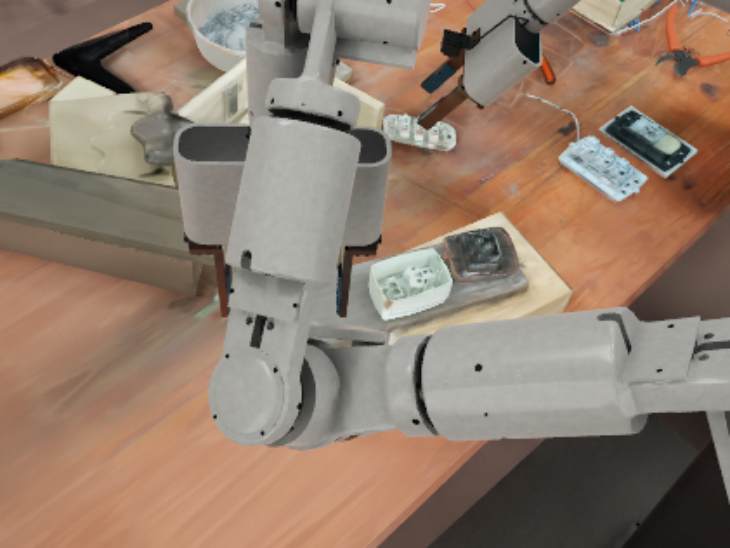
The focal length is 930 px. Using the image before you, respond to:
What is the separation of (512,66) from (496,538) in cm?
77.7

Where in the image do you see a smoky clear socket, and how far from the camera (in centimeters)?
(498, 247), 108.3 centimeters

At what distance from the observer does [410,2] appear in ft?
1.862

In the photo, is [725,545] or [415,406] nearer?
[415,406]

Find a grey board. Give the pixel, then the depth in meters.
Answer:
(18, 193), 1.069 meters

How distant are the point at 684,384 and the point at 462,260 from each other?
60.2 cm

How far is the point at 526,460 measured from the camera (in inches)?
62.09

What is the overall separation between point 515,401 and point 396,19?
0.243 m

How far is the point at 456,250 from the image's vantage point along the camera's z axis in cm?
108.9

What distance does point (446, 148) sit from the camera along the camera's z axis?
1283 mm

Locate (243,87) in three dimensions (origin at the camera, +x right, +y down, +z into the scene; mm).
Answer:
(-163, -250, 1252)

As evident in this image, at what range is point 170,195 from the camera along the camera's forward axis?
1091mm

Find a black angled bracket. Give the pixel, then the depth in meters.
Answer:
[92,52], 1.331 meters

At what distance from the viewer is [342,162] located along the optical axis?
0.578m

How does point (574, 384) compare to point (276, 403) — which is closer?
point (574, 384)

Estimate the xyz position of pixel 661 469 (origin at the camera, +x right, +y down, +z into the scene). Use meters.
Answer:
(0.512, 0.337, 1.593)

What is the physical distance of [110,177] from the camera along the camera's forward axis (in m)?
1.098

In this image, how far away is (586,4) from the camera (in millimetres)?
1507

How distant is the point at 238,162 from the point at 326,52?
0.141m

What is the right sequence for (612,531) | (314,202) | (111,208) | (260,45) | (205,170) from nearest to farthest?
(314,202) → (260,45) → (205,170) → (111,208) → (612,531)
